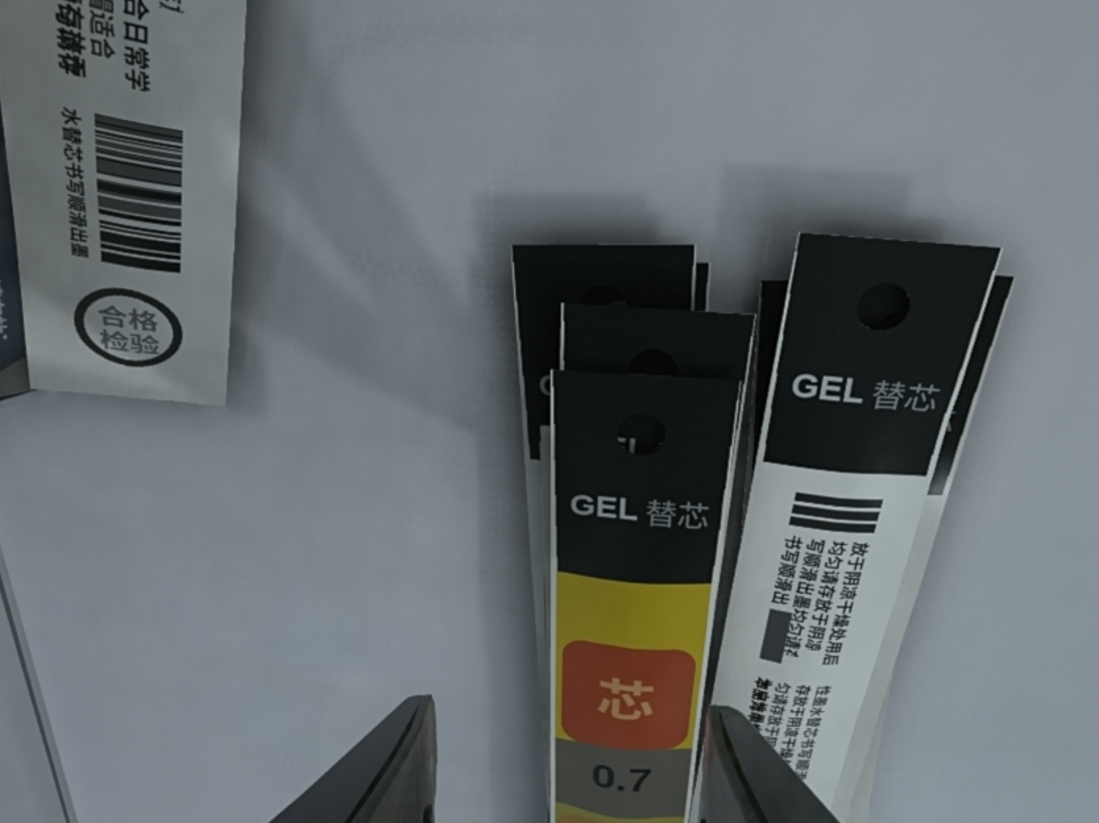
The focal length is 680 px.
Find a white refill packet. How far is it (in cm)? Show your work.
Pixel: (845, 491)
Edge pixels: (752, 478), (915, 528)
Size in pixels = sqrt((915 - 752)^2 + (528 - 478)^2) = 170 px
Actual size ≈ 2.7 cm
Distance = focal length * actual size / size in pixels = 680 * 2.7 / 170 = 10.8 cm
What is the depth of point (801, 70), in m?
0.09
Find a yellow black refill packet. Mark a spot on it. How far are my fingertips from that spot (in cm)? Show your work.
Where the fingertips would meet: pixel (564, 748), depth ≈ 8.8 cm
Yellow black refill packet: pixel (648, 540), depth ≈ 10.3 cm
Ahead = object depth - fingertip depth = 10.3 - 8.8 = 1.5 cm
Right of the fingertips ≈ 1.3 cm
Down from the fingertips ≈ -2.2 cm
Total distance = sqrt(ahead^2 + right^2 + down^2) = sqrt(1.5^2 + 1.3^2 + (-2.2)^2) = 3.0 cm
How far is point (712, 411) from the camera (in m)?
0.10
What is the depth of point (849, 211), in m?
0.10
